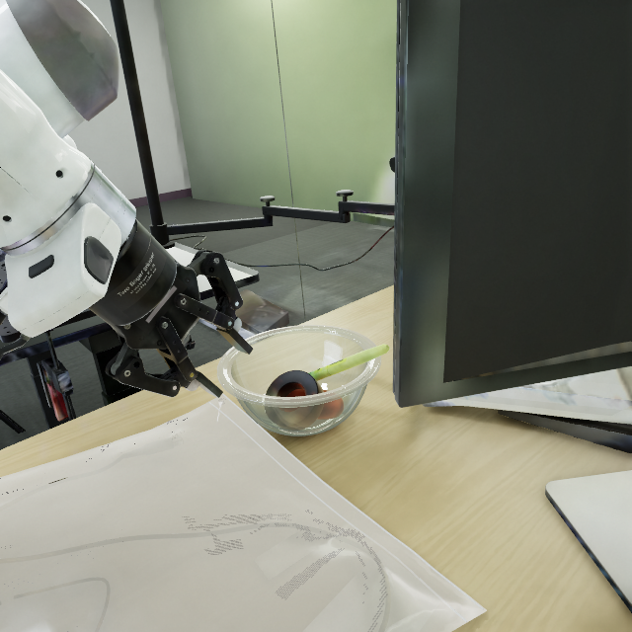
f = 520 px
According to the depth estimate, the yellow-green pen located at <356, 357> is 559 millimeters from the camera.
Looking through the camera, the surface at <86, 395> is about 2104 millimeters away.
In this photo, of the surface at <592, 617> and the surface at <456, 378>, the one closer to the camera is the surface at <456, 378>.
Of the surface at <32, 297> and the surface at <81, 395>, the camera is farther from the surface at <81, 395>.
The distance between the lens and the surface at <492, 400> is 550 millimeters.
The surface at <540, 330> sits 283 millimeters from the camera.
